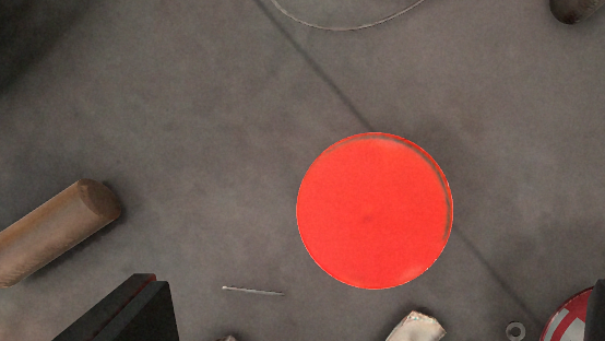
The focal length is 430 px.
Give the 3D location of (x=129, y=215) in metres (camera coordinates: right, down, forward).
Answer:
(-0.078, 0.023, 0.223)

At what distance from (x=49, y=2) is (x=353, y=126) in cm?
15.4

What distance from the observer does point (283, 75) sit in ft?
0.68

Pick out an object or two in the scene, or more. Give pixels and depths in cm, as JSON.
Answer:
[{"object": "short brown cylinder", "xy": [10, 262], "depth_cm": 20.9}, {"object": "red cap", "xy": [364, 186], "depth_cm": 14.7}]

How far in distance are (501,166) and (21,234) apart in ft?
0.69

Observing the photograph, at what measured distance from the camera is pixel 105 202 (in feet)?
0.69

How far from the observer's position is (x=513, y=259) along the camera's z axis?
18.3cm

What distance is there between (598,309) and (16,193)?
0.818 ft

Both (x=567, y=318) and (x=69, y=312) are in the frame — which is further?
(x=69, y=312)

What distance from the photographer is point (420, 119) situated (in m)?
0.19

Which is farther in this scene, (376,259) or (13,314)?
(13,314)

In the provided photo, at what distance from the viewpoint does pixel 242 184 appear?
0.21 m

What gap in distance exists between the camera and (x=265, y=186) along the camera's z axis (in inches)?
8.21

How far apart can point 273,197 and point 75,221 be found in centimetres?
8.2

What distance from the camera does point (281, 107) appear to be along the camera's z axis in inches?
8.18

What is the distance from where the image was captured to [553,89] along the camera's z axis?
7.11 inches

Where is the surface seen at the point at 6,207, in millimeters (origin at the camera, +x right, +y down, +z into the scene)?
(-136, 19, 236)

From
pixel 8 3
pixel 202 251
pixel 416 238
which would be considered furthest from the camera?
pixel 8 3
